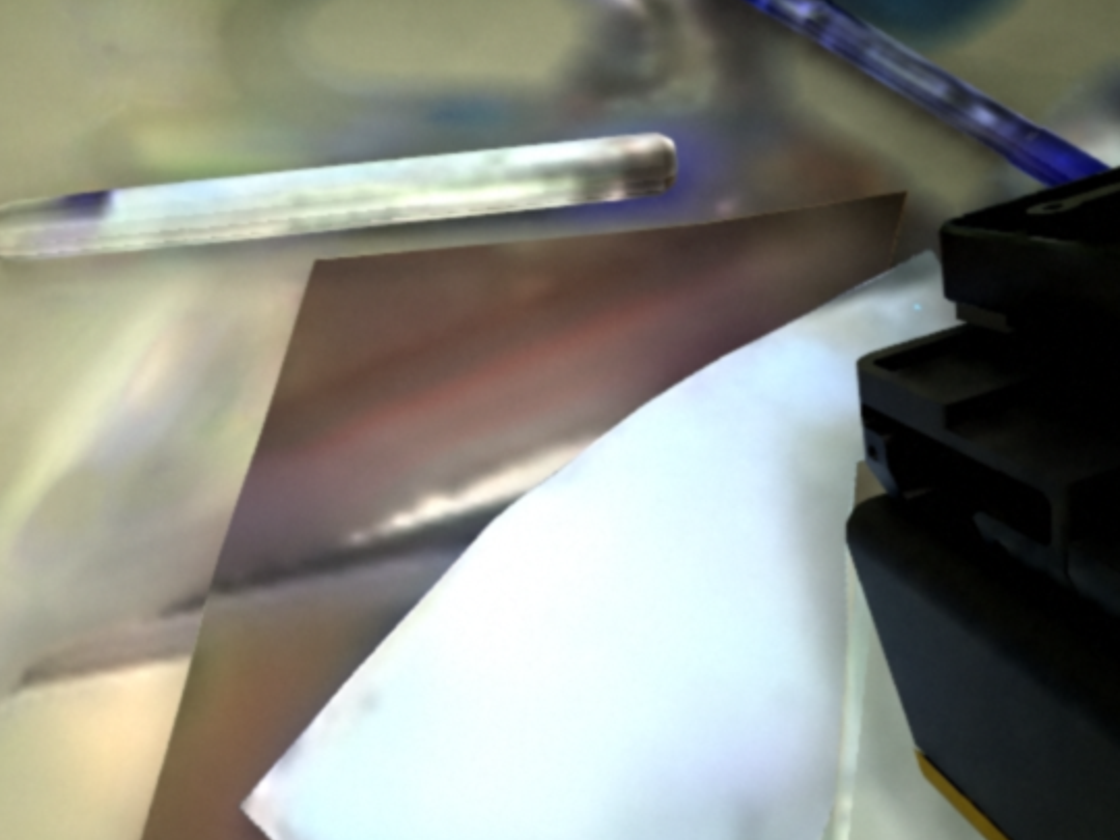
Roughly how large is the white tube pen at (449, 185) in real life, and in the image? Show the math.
Actual size ≈ 11.2 cm
Edge pixels: (184, 213), (675, 162)
Size in pixels = √((675 - 184)² + (213 - 162)²) = 494 px
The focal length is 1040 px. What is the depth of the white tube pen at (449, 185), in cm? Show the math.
Depth = focal length × actual size / size in pixels = 1040 × 11.2 / 494 = 23.6 cm
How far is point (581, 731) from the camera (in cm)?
18.7
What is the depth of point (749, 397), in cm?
20.4
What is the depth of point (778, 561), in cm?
19.1
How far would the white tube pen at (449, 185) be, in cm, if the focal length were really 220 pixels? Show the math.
Depth = focal length × actual size / size in pixels = 220 × 11.2 / 494 = 5.0 cm
